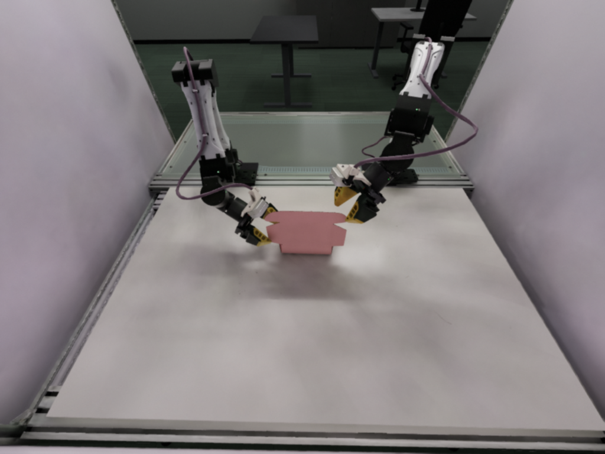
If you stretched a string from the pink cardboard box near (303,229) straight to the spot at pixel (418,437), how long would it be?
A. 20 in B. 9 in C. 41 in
A
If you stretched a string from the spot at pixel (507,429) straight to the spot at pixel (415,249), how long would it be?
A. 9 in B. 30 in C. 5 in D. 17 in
D
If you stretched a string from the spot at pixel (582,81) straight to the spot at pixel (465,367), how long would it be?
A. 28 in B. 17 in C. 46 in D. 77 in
A
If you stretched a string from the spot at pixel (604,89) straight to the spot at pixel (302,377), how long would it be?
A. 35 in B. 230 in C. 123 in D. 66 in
A
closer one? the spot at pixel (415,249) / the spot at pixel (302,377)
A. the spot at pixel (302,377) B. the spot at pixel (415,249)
A
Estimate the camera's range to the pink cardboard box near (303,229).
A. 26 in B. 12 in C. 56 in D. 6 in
A
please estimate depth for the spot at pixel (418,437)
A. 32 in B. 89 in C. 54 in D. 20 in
D
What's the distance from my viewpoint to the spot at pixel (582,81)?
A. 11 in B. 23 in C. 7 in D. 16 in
B
